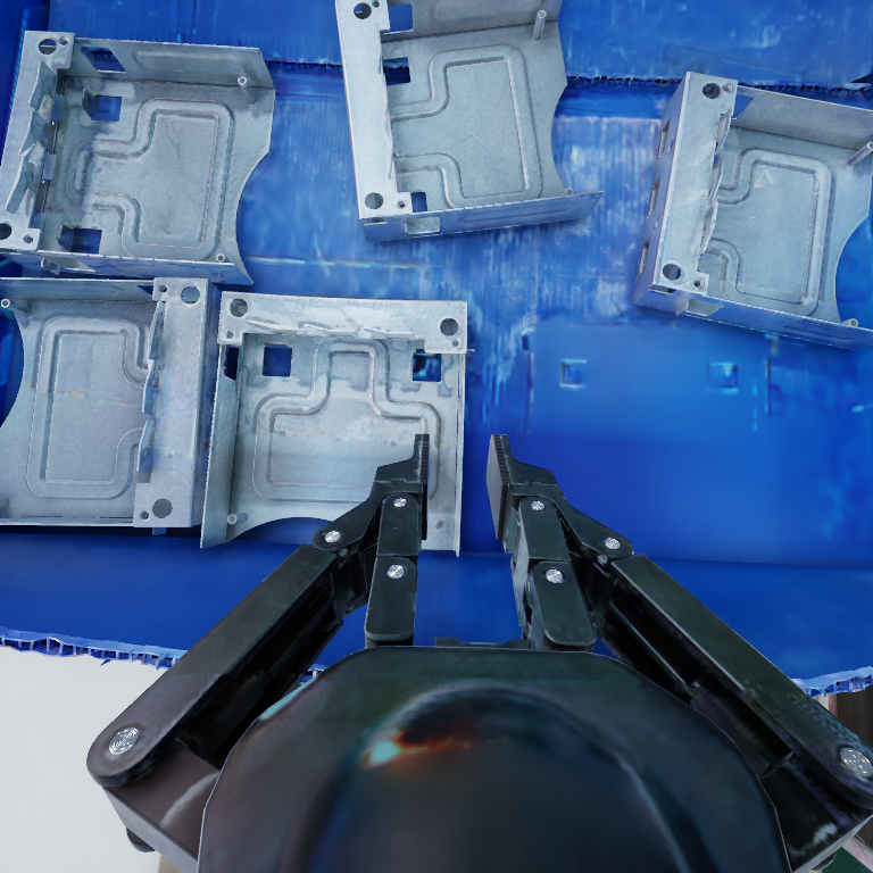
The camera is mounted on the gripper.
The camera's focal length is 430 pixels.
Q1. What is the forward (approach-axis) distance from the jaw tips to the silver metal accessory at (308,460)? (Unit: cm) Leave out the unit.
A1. 3

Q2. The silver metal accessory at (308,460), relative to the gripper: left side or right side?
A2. left

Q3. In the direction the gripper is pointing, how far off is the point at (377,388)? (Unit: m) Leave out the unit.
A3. 0.05

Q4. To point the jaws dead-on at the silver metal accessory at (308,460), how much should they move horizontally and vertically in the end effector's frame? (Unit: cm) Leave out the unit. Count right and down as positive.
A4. -7, 2

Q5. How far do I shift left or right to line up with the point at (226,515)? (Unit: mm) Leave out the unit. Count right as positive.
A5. -107

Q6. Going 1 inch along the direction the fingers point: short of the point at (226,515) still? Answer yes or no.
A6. no

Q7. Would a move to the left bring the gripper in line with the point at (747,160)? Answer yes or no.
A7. no

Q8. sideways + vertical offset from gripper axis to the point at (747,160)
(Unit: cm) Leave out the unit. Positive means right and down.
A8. 15, -11

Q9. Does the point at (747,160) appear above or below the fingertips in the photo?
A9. above

